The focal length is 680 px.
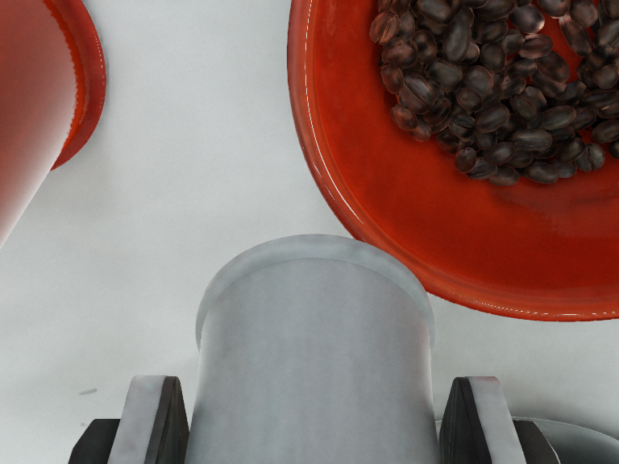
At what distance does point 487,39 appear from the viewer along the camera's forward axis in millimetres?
193

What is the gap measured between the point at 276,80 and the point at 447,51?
5.5cm

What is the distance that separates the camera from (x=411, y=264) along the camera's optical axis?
0.190 m

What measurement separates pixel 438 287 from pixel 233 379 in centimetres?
10.6

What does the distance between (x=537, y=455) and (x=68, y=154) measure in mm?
183

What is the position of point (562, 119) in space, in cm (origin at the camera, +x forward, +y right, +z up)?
(20.4, 7.6, 3.4)

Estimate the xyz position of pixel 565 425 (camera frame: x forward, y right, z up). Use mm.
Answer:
(315, 118, -89)

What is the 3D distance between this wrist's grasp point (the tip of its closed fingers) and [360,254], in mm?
25

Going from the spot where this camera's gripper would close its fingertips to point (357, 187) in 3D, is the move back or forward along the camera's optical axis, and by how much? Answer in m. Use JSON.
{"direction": "forward", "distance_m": 0.070}

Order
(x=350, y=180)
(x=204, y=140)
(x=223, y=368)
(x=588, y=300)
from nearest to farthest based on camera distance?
(x=223, y=368), (x=350, y=180), (x=588, y=300), (x=204, y=140)

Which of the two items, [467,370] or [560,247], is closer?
[560,247]

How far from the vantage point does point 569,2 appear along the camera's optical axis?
191 millimetres

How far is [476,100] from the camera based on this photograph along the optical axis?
0.632 feet

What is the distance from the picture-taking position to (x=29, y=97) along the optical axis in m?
0.170

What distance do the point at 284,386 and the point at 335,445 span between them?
0.012 metres

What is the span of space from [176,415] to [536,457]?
0.172ft

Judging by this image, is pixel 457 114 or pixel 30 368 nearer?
pixel 457 114

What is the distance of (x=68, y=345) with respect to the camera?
0.957ft

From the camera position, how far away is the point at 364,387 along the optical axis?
9.5cm

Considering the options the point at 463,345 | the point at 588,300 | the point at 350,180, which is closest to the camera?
the point at 350,180

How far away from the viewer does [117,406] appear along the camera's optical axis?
31.7cm

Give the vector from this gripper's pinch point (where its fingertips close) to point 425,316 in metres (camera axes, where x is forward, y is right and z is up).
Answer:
(0.010, 0.020, 0.012)

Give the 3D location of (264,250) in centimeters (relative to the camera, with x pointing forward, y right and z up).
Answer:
(11.6, -0.8, -0.3)

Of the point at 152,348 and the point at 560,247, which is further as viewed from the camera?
the point at 152,348

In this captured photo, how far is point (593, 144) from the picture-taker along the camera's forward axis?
0.211 meters

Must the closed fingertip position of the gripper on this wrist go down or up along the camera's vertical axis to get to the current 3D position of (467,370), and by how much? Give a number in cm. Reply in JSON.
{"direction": "down", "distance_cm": 3.4}

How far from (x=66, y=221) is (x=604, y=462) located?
0.793ft
